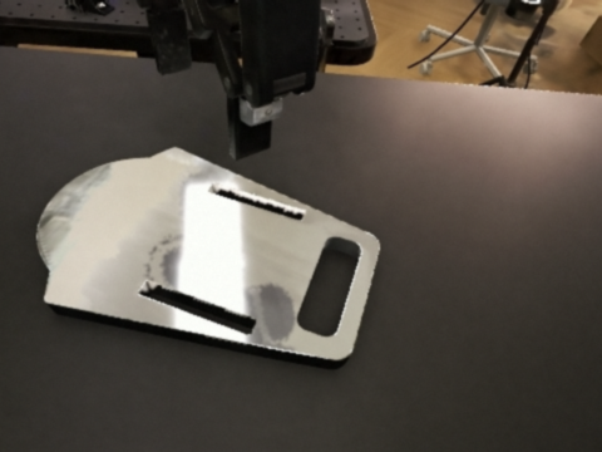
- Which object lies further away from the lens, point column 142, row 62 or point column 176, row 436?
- Point column 142, row 62
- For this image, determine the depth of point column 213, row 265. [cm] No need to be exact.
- Approximately 30 cm
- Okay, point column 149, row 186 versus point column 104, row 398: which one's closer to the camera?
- Point column 104, row 398
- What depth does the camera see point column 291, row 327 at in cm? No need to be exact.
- Approximately 28 cm
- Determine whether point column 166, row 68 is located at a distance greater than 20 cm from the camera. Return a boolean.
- True
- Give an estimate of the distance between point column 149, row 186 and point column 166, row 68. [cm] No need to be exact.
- Approximately 14 cm
